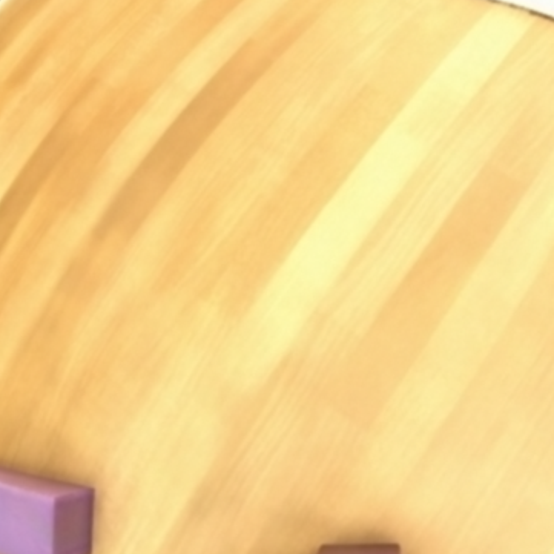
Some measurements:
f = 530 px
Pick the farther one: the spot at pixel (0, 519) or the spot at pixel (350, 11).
That would be the spot at pixel (350, 11).
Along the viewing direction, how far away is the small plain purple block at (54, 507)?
I'd estimate 214 mm.
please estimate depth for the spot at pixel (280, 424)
Its depth is about 240 mm.
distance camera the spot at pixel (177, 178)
That's 285 mm.
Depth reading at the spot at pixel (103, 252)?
Looks like 283 mm.
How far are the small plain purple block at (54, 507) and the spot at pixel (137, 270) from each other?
I get 125 mm.
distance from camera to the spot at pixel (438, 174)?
Approximately 256 mm.
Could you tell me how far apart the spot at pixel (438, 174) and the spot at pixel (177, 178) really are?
138 mm or so.
